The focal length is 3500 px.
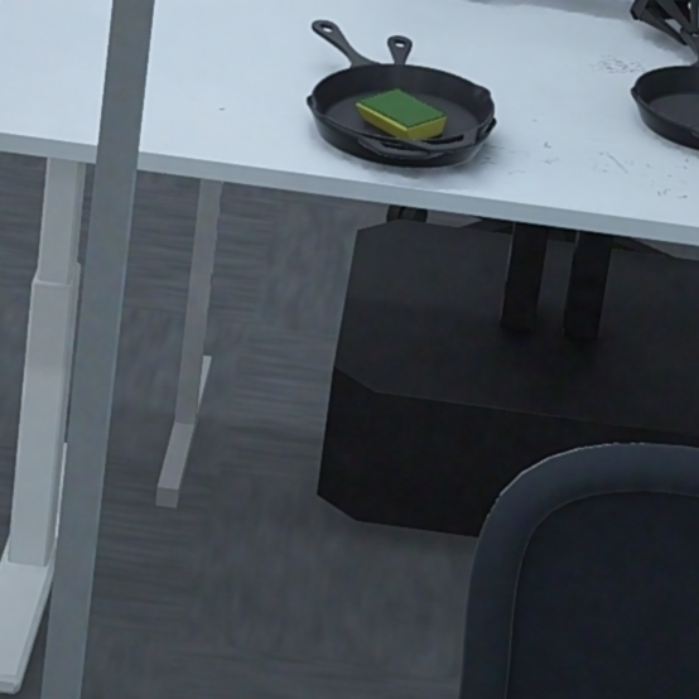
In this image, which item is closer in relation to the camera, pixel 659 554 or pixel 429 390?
pixel 659 554

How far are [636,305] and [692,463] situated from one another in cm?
233.3

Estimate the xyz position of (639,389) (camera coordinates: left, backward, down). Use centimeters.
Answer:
(-41.4, -499.7, 5.7)

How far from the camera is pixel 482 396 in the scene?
4.917 m

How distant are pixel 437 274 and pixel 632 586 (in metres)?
2.312

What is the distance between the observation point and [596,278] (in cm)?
508.4

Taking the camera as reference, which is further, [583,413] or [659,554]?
[583,413]

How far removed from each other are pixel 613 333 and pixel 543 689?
2.177 meters

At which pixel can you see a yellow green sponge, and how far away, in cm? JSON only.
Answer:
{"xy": [415, 114], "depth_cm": 419.8}

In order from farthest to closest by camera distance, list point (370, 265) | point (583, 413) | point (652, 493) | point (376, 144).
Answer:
point (370, 265) → point (583, 413) → point (376, 144) → point (652, 493)

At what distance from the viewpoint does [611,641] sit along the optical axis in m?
2.999

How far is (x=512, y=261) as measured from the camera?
5082mm

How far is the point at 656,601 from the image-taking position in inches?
117.77

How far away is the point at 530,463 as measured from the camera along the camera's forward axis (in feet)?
16.163

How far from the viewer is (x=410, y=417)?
16.103 feet

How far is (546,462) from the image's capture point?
115.03 inches

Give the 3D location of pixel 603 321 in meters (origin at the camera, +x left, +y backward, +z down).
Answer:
(-0.378, -5.190, -0.042)

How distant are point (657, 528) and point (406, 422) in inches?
77.09
